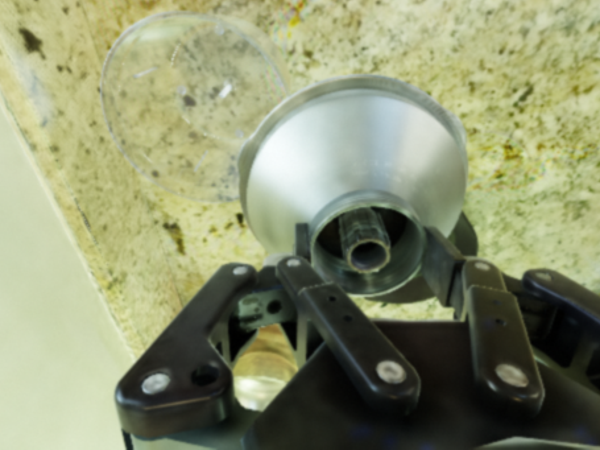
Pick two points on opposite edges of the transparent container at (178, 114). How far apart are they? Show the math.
Actual size ≈ 13.5 cm
Edge pixels: (147, 179), (228, 16)
Size in the image = √((228 − 147)² + (179 − 16)²) = 182 px
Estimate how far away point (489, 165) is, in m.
0.367
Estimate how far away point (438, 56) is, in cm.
30.8
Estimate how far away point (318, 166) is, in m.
0.160
